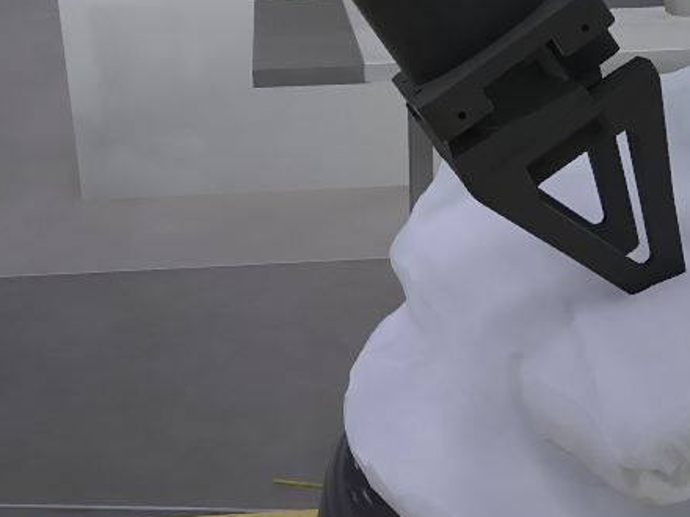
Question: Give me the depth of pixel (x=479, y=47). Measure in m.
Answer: The camera is 0.433 m from pixel (x=479, y=47).

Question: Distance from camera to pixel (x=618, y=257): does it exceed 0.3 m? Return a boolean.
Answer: True

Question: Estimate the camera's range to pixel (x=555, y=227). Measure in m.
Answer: Close to 0.430 m.

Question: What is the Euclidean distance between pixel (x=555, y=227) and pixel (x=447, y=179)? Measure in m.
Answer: I'd say 0.209 m.

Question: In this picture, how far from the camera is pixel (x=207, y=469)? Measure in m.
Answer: It's roughly 2.414 m from the lens.

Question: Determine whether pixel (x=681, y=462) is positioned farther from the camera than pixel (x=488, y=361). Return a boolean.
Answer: False

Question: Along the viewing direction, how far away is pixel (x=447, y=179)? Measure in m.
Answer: It's roughly 0.637 m from the lens.

